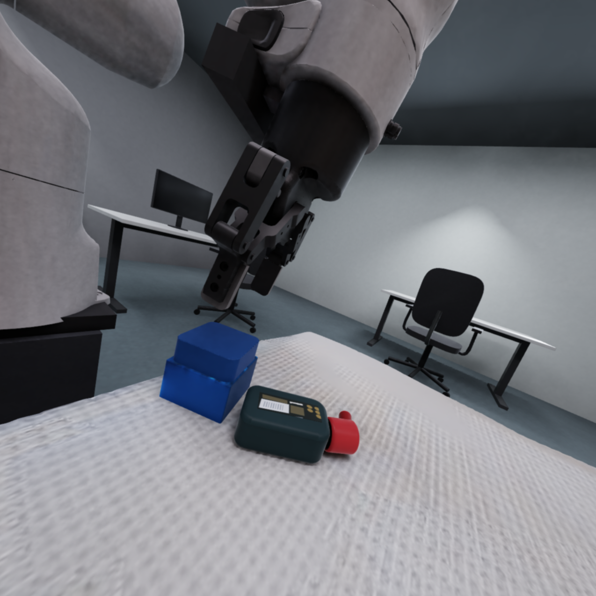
whats closer to the camera the dark green bottle @ x=284, y=428 or the spot at pixel x=165, y=563
a. the dark green bottle @ x=284, y=428
b. the spot at pixel x=165, y=563
b.
How far is the spot at pixel x=244, y=530 from me, looking through this camera?
a. 0.130 m
b. 0.223 m
c. 0.382 m
a.
What's the length of the vector from the dark green bottle @ x=284, y=428 to the blue block @ x=221, y=362?
a. 0.072 m
b. 0.038 m
a.
Please determine whether the spot at pixel x=448, y=430 is closer to the camera than the blue block @ x=221, y=362.
a. No
b. Yes
a.
Compare the spot at pixel x=441, y=511 with the spot at pixel x=167, y=231: which one is closer to the camera?
a. the spot at pixel x=167, y=231
b. the spot at pixel x=441, y=511
b.
